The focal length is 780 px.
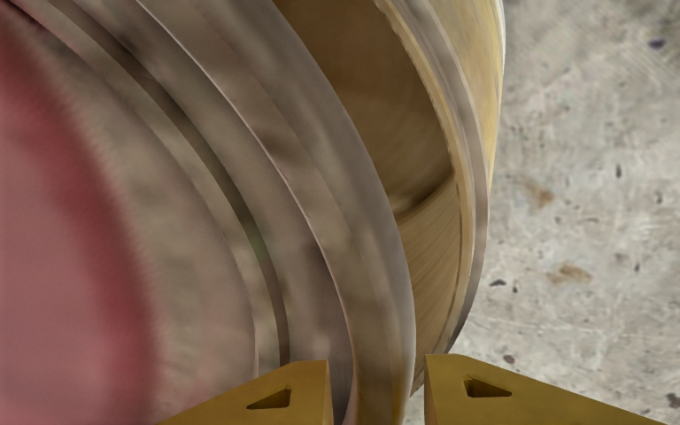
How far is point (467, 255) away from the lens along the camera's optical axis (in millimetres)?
137

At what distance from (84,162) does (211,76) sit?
32 millimetres

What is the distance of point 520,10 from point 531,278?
8.9 cm

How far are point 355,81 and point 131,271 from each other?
0.136 meters

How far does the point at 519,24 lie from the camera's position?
0.215m

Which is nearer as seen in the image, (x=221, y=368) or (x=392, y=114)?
(x=221, y=368)

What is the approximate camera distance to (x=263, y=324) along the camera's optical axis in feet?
0.333

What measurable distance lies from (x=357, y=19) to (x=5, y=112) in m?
0.140

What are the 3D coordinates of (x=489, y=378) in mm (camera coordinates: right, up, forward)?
(16, -18, 86)

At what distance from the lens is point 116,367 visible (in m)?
0.120

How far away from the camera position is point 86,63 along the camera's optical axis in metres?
0.087

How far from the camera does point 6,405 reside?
134 mm

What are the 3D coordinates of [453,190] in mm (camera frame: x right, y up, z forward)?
(32, 6, 222)

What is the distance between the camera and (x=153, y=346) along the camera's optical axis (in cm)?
11.5

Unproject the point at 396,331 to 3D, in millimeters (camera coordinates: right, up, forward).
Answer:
(6, -13, 88)

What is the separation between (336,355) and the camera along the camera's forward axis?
0.104m

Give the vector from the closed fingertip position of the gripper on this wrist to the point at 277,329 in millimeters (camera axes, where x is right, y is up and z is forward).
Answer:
(-13, 6, 3)

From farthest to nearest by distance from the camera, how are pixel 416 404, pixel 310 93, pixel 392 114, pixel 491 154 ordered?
pixel 416 404 > pixel 392 114 > pixel 491 154 > pixel 310 93

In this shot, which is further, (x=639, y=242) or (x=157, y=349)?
(x=639, y=242)

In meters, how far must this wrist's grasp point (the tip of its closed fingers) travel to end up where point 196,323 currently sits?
0.028

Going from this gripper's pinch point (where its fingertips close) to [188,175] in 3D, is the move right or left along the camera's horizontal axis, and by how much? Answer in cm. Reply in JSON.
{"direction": "left", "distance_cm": 2.2}

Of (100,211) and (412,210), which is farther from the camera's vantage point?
(412,210)

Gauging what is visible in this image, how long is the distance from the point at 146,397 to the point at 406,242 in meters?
0.119

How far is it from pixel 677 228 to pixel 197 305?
0.573 feet

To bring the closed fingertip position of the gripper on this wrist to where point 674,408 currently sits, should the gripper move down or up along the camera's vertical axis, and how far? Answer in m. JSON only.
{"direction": "down", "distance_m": 0.046}

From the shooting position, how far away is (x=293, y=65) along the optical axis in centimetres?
7.5

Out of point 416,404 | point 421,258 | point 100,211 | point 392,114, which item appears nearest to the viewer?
point 100,211
